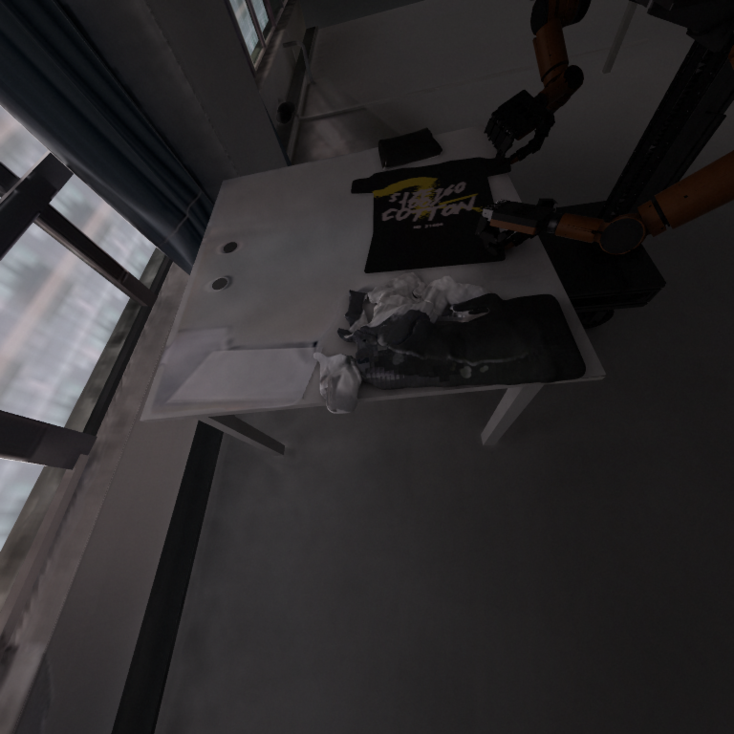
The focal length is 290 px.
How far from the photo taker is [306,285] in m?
0.982

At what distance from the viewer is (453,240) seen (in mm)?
955

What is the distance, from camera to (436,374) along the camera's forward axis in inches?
28.23

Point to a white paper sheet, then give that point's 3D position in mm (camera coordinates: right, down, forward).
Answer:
[266, 377], at (-285, 28, 830)

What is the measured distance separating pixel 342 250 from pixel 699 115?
3.559ft

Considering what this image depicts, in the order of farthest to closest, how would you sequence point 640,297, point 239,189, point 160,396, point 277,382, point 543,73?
point 239,189, point 640,297, point 543,73, point 160,396, point 277,382

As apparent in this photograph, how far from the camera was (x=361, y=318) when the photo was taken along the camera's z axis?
0.835 meters

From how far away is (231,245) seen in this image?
3.818 ft

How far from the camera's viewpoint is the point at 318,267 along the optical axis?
3.326 feet

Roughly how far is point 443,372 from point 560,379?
0.257m

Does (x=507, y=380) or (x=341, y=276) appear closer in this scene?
(x=507, y=380)

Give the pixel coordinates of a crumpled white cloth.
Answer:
(342,370)

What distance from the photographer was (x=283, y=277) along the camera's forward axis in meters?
1.020

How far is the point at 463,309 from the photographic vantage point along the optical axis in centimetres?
77.3

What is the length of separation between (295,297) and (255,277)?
20.4 centimetres

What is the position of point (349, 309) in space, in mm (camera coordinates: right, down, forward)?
(-52, -171, 869)

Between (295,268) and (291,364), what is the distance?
39.5 centimetres

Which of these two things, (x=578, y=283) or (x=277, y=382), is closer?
(x=277, y=382)

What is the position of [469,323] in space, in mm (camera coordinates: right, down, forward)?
(262, -111, 748)
